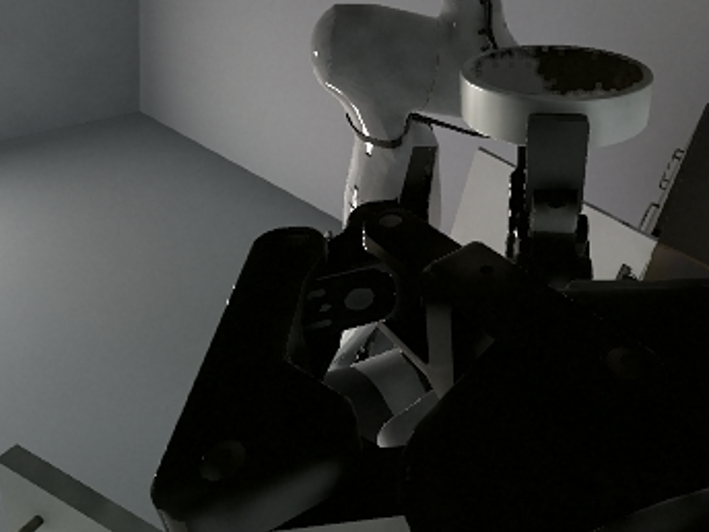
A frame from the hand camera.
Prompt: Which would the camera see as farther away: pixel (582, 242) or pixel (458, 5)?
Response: Pixel (458, 5)

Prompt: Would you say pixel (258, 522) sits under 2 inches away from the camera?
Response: No

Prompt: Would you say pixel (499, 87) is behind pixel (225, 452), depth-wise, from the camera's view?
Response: Yes

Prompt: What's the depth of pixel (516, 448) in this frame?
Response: 2.8 inches

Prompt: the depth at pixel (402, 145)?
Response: 25.9 inches

